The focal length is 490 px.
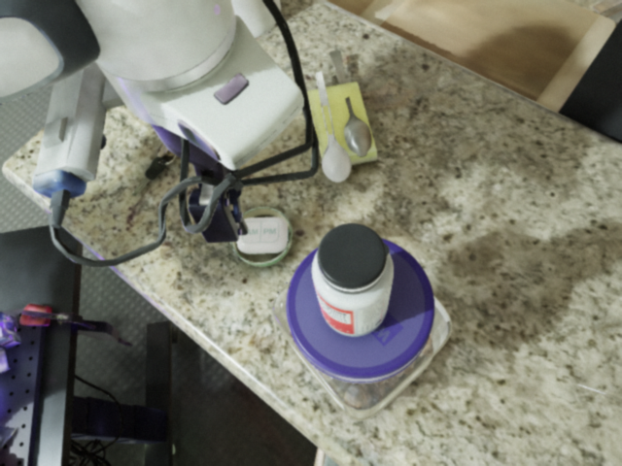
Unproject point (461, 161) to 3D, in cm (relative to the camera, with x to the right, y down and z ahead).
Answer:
(18.8, -8.9, 61.2)

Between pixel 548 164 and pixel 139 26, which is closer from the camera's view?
pixel 139 26

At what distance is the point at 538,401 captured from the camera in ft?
1.616

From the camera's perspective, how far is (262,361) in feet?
1.752

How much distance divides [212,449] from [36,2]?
141.1 centimetres

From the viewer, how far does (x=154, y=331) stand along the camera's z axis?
1.467 meters

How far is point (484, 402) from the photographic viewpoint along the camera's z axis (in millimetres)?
497

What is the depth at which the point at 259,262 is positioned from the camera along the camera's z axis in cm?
56.5

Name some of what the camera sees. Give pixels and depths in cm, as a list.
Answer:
- metal spoon (360,132): 60.4 cm
- yellow sponge (337,96): 64.5 cm

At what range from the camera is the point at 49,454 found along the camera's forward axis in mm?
732

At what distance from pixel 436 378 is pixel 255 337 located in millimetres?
200

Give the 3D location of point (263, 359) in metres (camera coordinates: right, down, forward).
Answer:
(-0.051, 0.138, 0.535)

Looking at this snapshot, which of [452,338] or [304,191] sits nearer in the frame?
[452,338]

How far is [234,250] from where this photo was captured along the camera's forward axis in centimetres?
57.2

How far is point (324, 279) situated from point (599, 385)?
0.374 meters

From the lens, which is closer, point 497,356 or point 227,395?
point 497,356

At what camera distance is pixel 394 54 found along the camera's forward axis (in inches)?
27.26

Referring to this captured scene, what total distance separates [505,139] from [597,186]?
119 mm
